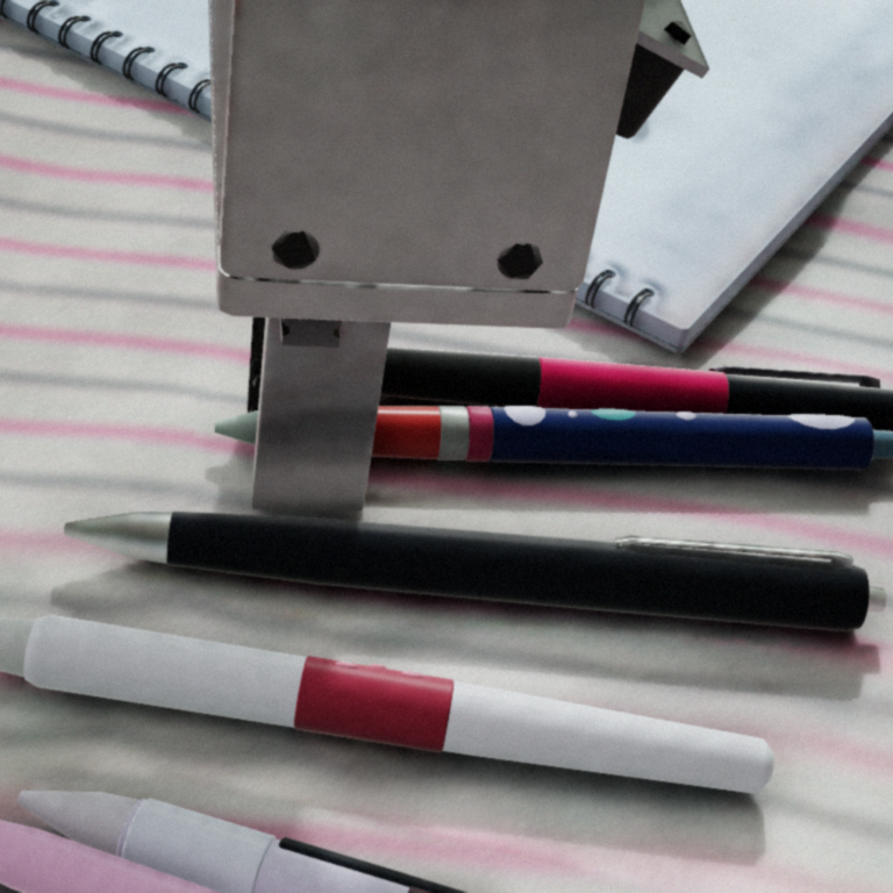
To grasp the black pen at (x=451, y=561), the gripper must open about 12mm.
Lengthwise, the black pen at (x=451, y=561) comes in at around 144mm.
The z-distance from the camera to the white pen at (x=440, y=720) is 285mm.
